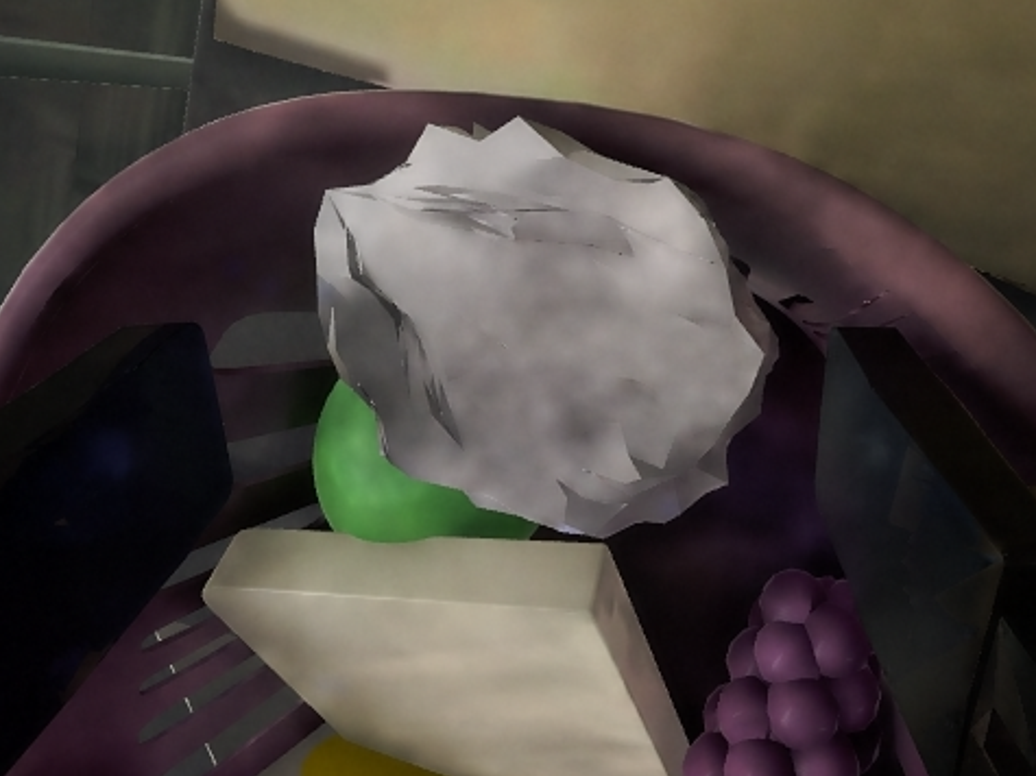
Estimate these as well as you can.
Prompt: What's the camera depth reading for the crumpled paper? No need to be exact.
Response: About 3 inches.

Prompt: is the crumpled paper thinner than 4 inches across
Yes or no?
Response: Yes.

